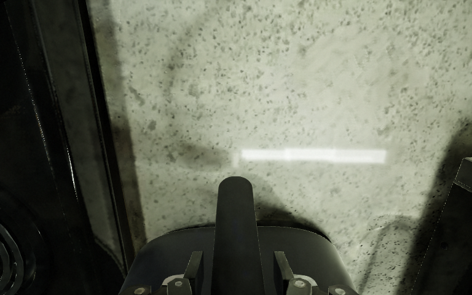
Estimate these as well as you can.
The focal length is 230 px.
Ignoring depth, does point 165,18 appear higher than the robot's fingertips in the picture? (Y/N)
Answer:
Y.
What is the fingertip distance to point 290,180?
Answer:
12.5 cm.
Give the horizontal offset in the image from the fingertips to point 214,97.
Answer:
Left by 2.4 cm.
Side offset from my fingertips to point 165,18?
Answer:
Left by 6.5 cm.
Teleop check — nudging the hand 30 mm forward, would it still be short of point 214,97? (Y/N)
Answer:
Y.
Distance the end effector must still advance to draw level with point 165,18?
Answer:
4.3 cm.
